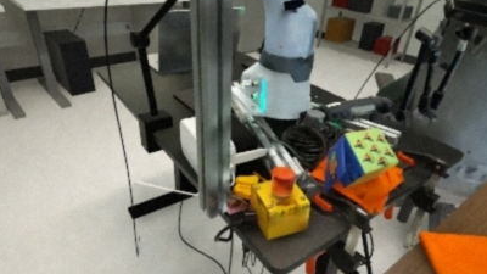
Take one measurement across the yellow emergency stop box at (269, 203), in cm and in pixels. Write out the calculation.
Real span ≈ 10.3 cm
Edge pixels: (242, 211), (304, 195)
Apparent span = √((304 − 242)² + (211 − 195)²) = 64 px
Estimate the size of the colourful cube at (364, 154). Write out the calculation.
Real span ≈ 11.5 cm
Edge pixels: (326, 167), (389, 146)
Apparent span = √((389 − 326)² + (167 − 146)²) = 66 px
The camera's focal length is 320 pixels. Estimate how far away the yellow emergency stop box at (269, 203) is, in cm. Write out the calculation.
Depth = focal length × real span / apparent span = 320 × 10.3 / 64 = 51.5 cm
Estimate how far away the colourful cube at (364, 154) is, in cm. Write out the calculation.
Depth = focal length × real span / apparent span = 320 × 11.5 / 66 = 55.8 cm
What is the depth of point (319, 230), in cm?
53.0
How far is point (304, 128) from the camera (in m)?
0.682
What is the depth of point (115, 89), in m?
0.981
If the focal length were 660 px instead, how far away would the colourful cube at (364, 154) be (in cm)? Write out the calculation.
Depth = focal length × real span / apparent span = 660 × 11.5 / 66 = 115.0 cm
